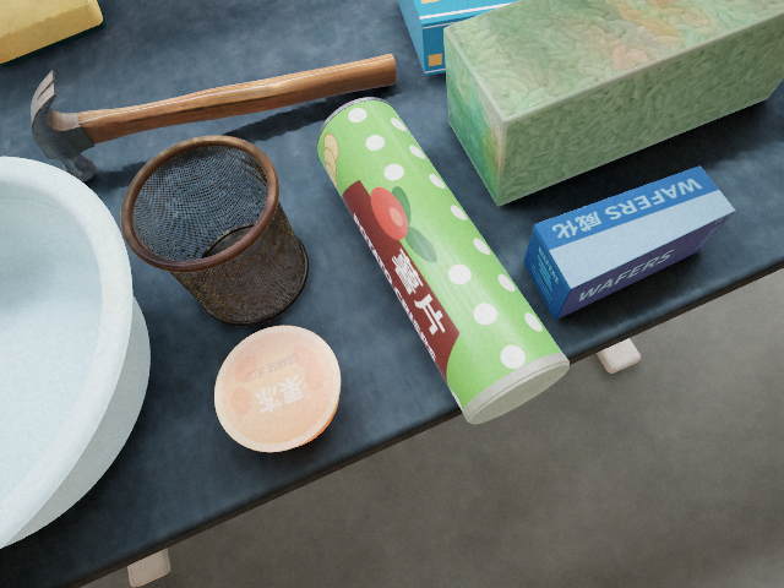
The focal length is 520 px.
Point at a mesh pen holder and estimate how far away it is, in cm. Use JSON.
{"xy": [235, 295], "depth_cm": 34.1}
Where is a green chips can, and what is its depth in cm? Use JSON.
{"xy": [441, 273], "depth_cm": 30.9}
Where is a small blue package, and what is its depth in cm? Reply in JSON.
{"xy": [668, 210], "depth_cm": 33.1}
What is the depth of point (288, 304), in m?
0.38
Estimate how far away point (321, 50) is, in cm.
49.7
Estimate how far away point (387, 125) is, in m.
0.36
